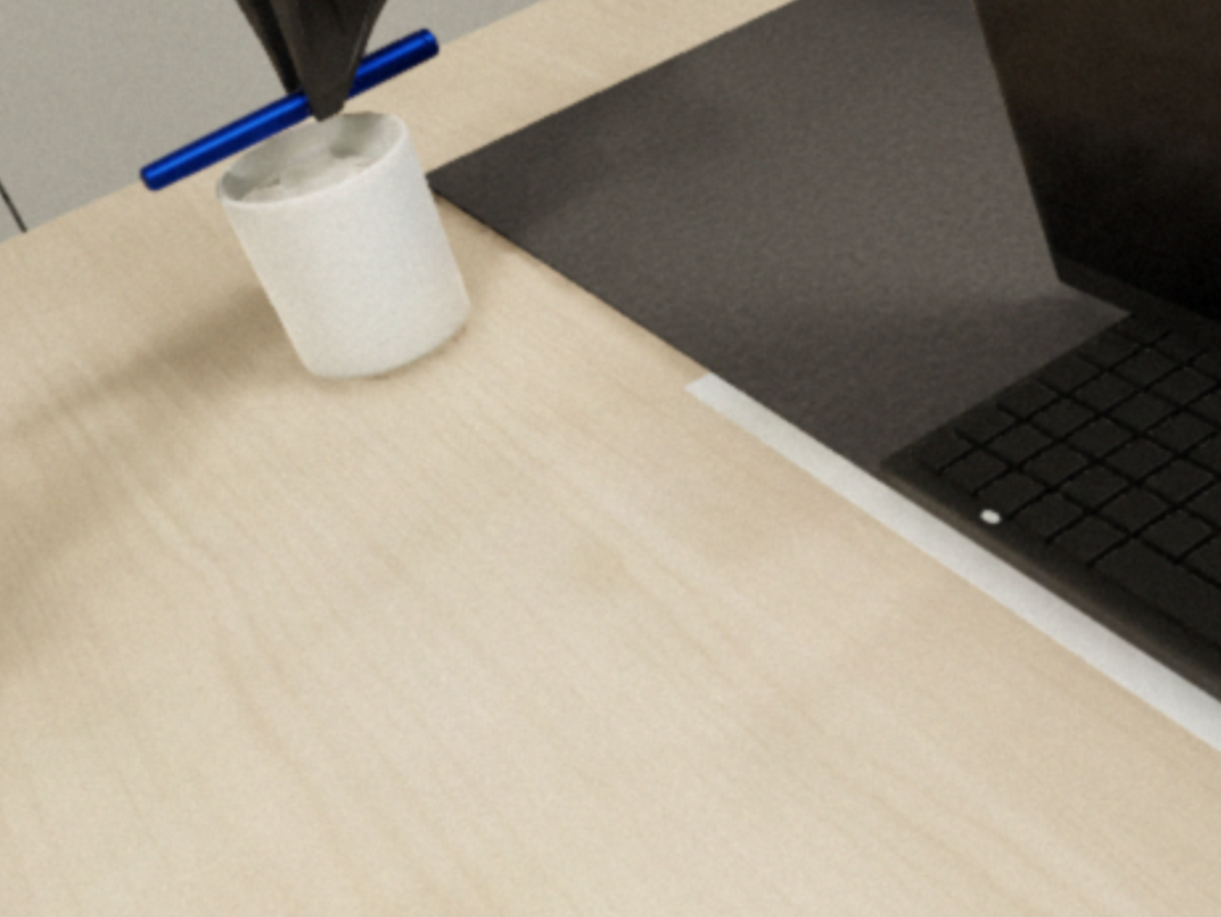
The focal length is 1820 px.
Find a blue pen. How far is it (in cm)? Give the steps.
Pixel: (233, 136)
Edge pixels: (142, 184), (308, 101)
Apparent span = √((308 - 142)² + (184 - 101)²) = 186 px
Physical span ≈ 7.6 cm
Distance from the camera = focal length · physical span / apparent span = 1820 · 7.6 / 186 = 74.4 cm
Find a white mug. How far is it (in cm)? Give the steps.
Pixel: (323, 255)
Edge pixels: (264, 289), (435, 204)
Apparent span = √((435 - 264)² + (289 - 204)²) = 191 px
Physical span ≈ 8.0 cm
Distance from the camera = focal length · physical span / apparent span = 1820 · 8.0 / 191 = 76.2 cm
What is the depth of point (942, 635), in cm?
57.1
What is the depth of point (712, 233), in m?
0.82
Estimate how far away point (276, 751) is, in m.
0.60
